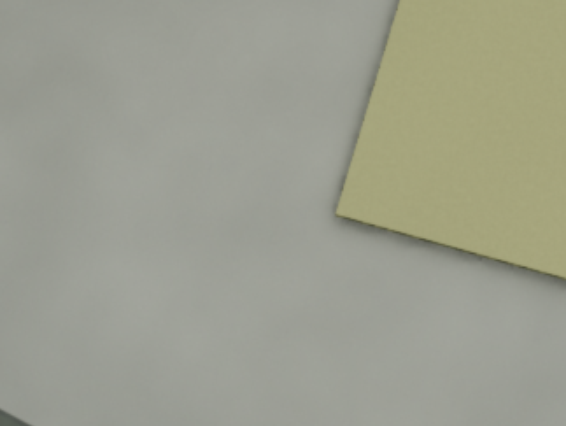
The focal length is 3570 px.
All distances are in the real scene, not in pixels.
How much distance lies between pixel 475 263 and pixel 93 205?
0.950 ft

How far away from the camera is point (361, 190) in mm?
2665

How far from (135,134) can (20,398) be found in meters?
0.219

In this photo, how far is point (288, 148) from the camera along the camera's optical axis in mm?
2683

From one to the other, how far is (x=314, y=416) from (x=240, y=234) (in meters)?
0.149

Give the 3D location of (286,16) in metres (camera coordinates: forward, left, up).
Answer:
(2.707, -0.003, 0.149)

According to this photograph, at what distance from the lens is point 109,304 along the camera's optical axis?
2660 mm

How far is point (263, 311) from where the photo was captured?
2653 millimetres

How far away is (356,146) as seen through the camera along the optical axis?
2.673 m

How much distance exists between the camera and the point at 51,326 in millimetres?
2657

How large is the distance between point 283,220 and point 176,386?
14.9 cm

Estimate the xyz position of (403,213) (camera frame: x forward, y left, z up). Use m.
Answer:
(2.659, -0.090, 0.000)

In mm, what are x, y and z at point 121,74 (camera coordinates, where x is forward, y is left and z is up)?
(2702, 122, 105)

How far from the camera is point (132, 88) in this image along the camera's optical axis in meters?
2.699

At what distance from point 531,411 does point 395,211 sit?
0.181 metres

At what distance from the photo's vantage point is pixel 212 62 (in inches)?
106.34

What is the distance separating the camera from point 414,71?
2.685m
